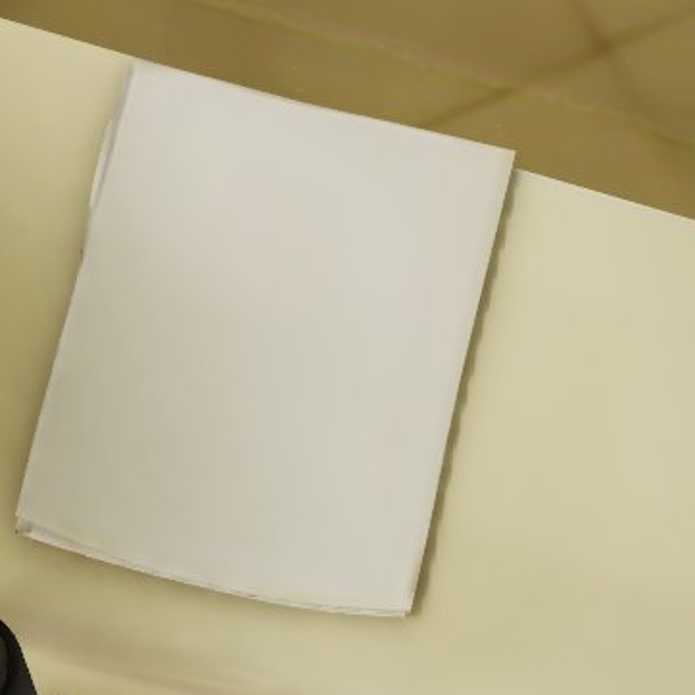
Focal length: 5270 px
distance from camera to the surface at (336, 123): 2.3 m
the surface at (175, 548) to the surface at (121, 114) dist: 0.2 m
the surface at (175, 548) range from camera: 2.2 m
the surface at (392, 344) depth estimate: 2.3 m
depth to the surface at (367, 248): 2.3 m
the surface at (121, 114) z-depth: 2.3 m
